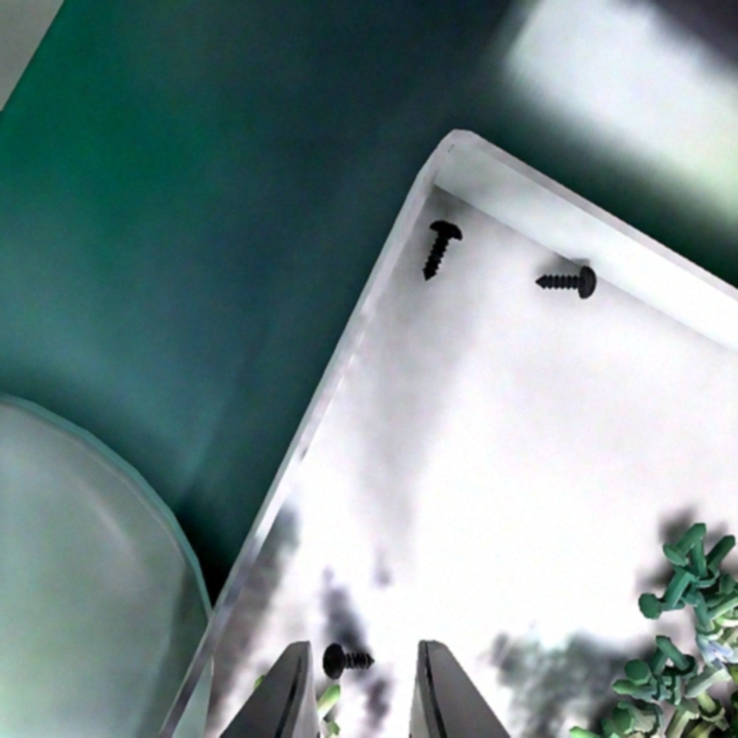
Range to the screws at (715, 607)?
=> 11.0 centimeters.
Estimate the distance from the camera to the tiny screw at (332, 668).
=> 9.5 centimeters.
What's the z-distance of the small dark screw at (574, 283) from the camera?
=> 9.6 centimeters.
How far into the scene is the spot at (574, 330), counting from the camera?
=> 10.1 centimeters.
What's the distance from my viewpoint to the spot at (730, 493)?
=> 11.2 centimeters.
